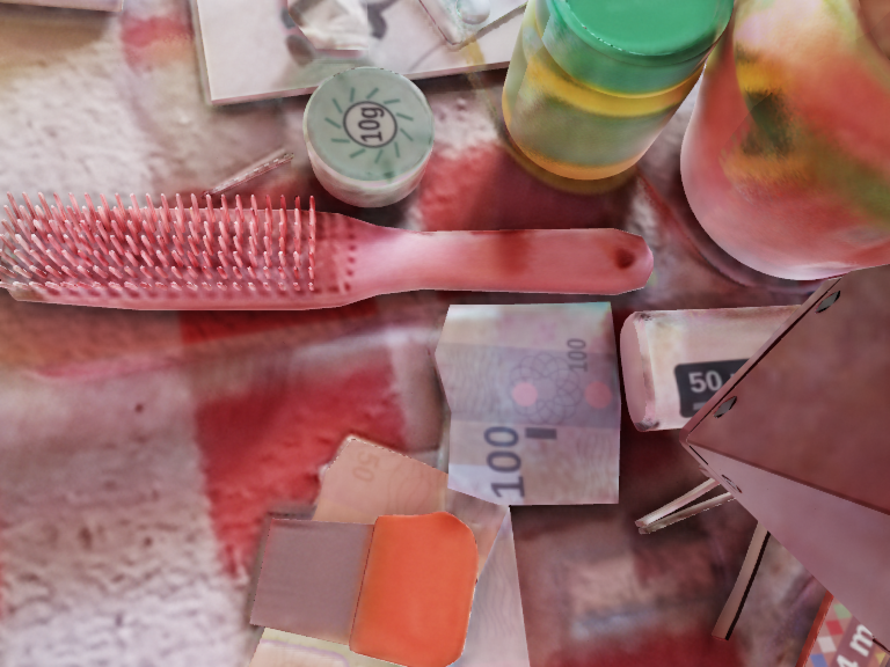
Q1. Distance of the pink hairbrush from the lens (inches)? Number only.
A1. 11.7

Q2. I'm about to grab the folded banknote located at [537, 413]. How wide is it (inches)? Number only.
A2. 2.6

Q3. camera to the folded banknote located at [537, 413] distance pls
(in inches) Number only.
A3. 12.1

